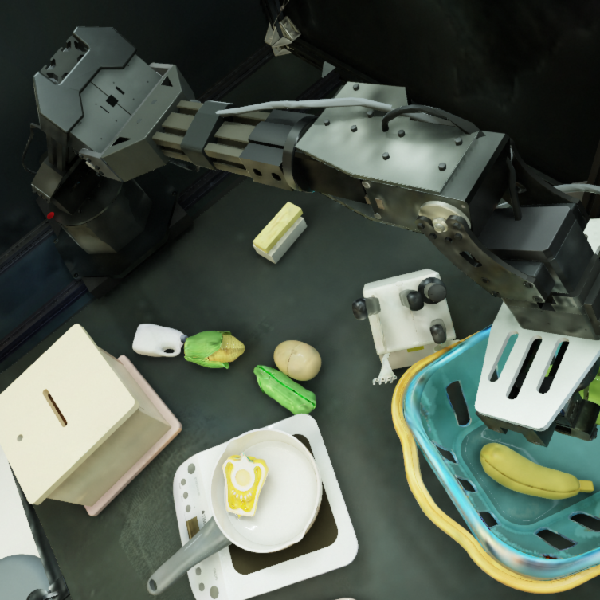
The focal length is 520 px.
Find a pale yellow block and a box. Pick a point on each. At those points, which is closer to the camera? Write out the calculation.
Pale yellow block: pixel (289, 213), depth ≈ 69.9 cm
Box: pixel (103, 414), depth ≈ 56.0 cm
Depths: 56.0 < 69.9
Closer to the camera: box
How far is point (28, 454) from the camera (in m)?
0.569
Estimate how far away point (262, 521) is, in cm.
52.5
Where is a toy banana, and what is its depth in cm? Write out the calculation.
Pixel: (526, 470)
Edges: (527, 494), (539, 465)
Span in pixels = sqrt((539 - 527)^2 + (494 - 465)^2) = 31 px
True span ≈ 2.9 cm
Distance = focal length * true span / span in pixels = 520 * 2.9 / 31 = 48.6 cm
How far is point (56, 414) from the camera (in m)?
0.584
